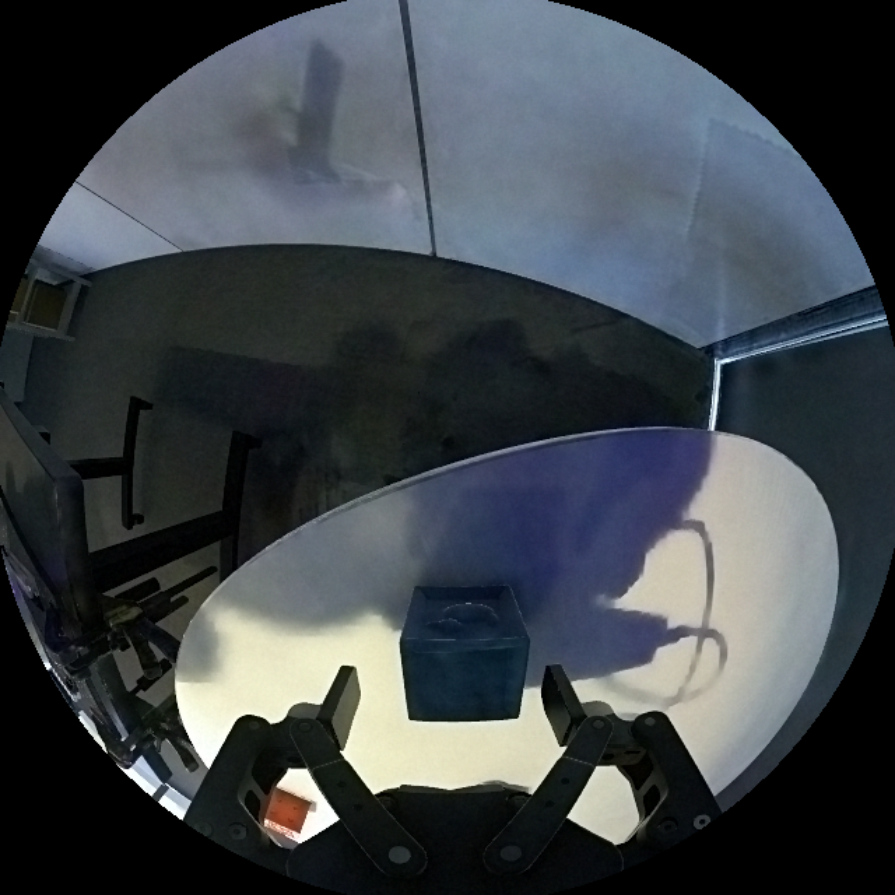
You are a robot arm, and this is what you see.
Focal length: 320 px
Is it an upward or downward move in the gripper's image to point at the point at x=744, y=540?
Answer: Head up to aim at the point at x=744, y=540.
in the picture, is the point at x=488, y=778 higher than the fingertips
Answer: No.
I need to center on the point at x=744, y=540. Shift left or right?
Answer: My answer: right.
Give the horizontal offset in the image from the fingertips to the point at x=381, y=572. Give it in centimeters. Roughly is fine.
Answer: From here, 4 centimetres left.
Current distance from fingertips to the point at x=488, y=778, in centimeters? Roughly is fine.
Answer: The fingertips are 20 centimetres from the point at x=488, y=778.
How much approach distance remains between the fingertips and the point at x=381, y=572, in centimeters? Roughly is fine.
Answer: 4 centimetres more.
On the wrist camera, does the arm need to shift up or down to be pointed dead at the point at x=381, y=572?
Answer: I'd say up.
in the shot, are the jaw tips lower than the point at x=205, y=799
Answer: No.
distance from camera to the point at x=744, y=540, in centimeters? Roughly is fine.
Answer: It's about 16 centimetres away.
